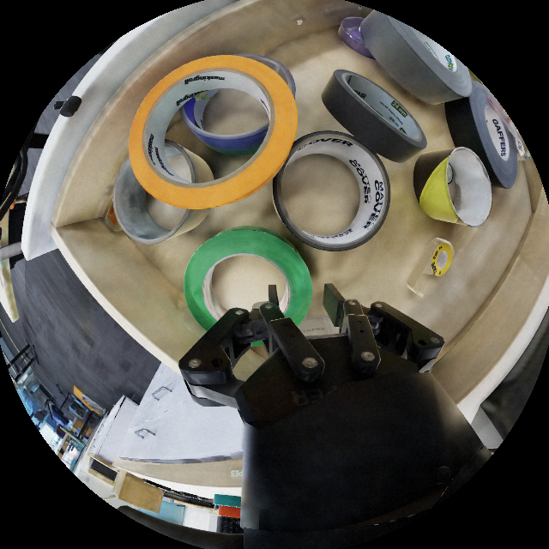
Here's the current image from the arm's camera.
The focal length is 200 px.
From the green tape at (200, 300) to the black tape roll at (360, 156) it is 18cm.
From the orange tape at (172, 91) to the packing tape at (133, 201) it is 11cm.
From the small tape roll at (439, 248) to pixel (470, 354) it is 14cm.
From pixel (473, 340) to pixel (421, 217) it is 15cm.
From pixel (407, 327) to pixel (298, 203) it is 13cm.
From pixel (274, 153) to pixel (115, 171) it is 15cm.
